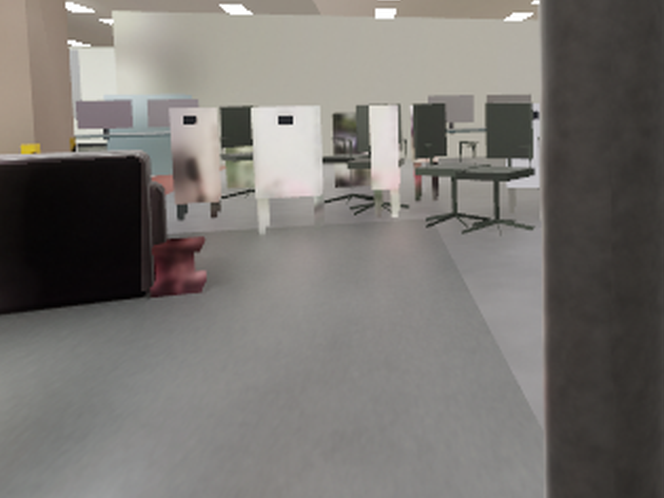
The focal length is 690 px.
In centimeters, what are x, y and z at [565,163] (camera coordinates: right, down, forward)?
(3.1, -1.1, 8.5)

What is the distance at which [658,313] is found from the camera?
0.086 m

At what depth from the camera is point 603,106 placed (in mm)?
80

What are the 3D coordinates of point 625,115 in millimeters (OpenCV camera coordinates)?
(37, -17, 79)

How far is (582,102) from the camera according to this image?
81mm

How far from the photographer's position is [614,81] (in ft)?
0.258

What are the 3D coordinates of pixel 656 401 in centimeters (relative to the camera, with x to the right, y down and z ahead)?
(4.5, 2.2, 8.8)

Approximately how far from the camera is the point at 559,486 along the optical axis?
96mm

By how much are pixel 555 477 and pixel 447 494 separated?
1965 mm

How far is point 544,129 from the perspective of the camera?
3.49 inches

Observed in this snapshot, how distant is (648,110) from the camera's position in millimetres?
79

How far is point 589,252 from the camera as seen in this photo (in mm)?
85

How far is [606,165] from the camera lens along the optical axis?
0.267ft
